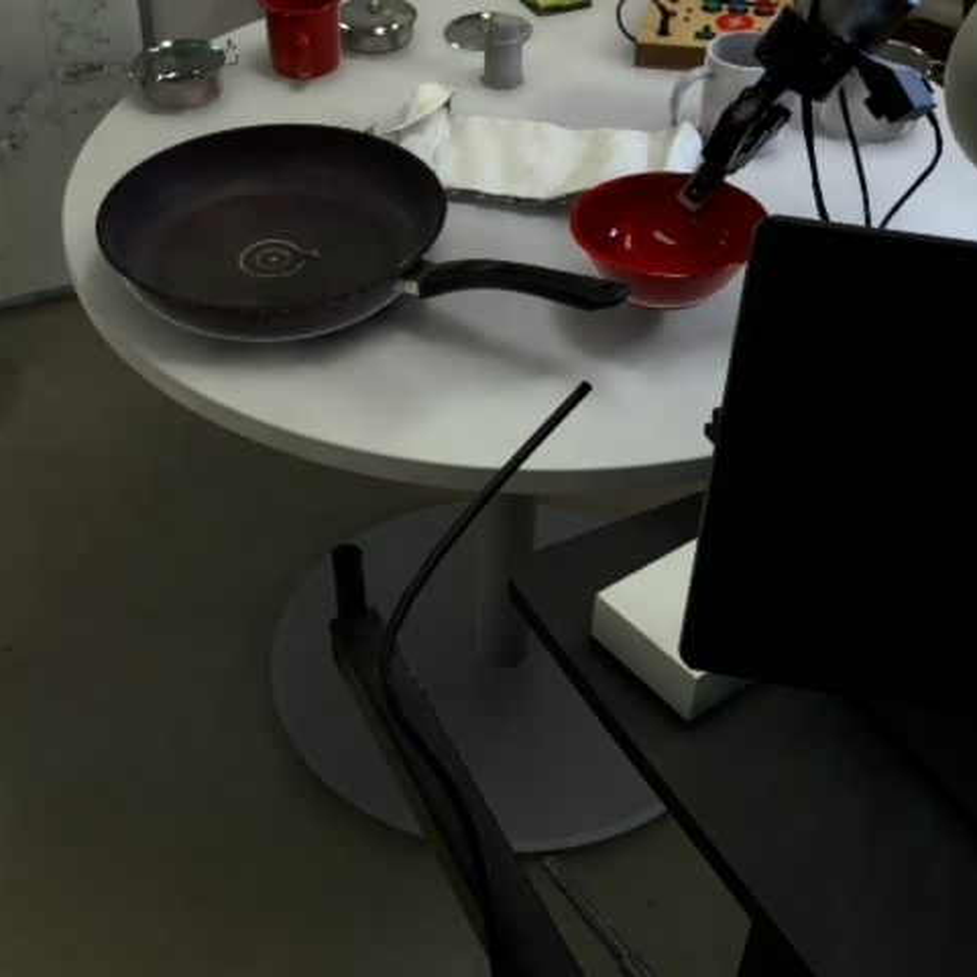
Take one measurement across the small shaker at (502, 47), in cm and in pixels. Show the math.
Physical size ~ 7.6 cm
Edge pixels: (502, 14), (502, 89)
Apparent size = 89 - 14 = 75 px
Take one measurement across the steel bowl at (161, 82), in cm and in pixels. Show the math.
Physical size ~ 10.8 cm
Edge pixels: (124, 74), (223, 74)
Apparent size = 223 - 124 = 99 px
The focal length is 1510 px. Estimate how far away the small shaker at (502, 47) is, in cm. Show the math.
Depth = focal length * physical size / apparent size = 1510 * 7.6 / 75 = 153.0 cm
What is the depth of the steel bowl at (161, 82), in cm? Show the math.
Depth = focal length * physical size / apparent size = 1510 * 10.8 / 99 = 164.7 cm
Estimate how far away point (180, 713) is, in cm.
194.4
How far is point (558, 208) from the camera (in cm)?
142.1
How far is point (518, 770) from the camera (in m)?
1.813
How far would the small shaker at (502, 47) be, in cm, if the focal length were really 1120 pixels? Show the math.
Depth = focal length * physical size / apparent size = 1120 * 7.6 / 75 = 113.5 cm
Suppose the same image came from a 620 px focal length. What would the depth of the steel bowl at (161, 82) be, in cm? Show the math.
Depth = focal length * physical size / apparent size = 620 * 10.8 / 99 = 67.6 cm
